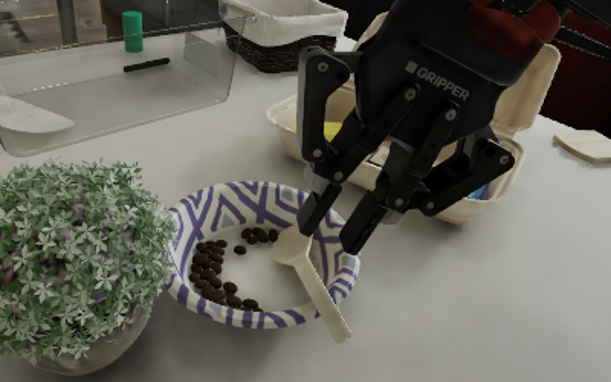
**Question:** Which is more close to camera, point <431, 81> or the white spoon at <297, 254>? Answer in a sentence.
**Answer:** From the camera's viewpoint, the closer of point <431, 81> and the white spoon at <297, 254> is point <431, 81>.

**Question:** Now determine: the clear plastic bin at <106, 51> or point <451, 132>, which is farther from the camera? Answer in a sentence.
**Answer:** Between the clear plastic bin at <106, 51> and point <451, 132>, the more distant from the lens is the clear plastic bin at <106, 51>.

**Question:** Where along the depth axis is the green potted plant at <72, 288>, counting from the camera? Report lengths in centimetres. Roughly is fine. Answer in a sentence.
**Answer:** The distance from the camera to the green potted plant at <72, 288> is 22 cm.

